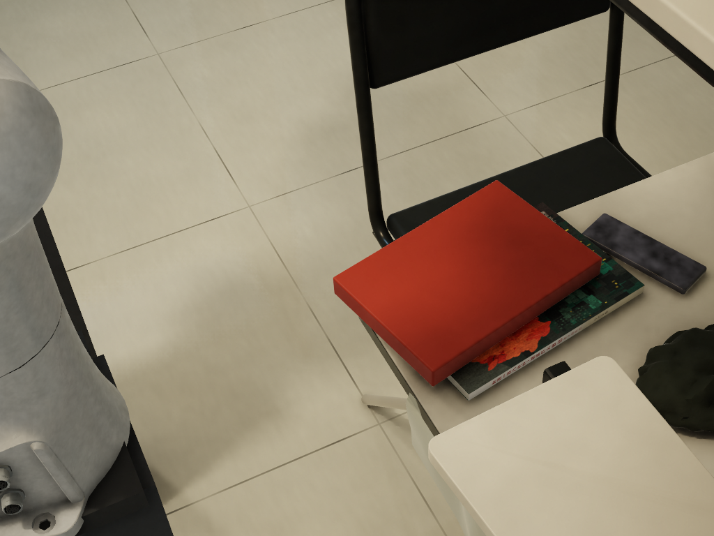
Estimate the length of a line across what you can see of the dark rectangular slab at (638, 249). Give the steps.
Real size ≈ 11.8 cm
Opposite edges: (591, 224), (696, 281)
Size in pixels = √((696 − 591)² + (281 − 224)²) = 119 px
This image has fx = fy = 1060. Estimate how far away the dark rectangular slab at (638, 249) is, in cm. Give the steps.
Distance = focal length × real size / size in pixels = 1060 × 11.8 / 119 = 105.1 cm
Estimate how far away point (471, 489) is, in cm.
66.6
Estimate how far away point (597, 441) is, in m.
0.685
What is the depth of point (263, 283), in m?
2.023
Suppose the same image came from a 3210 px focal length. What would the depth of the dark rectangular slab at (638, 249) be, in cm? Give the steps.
Distance = focal length × real size / size in pixels = 3210 × 11.8 / 119 = 318.3 cm
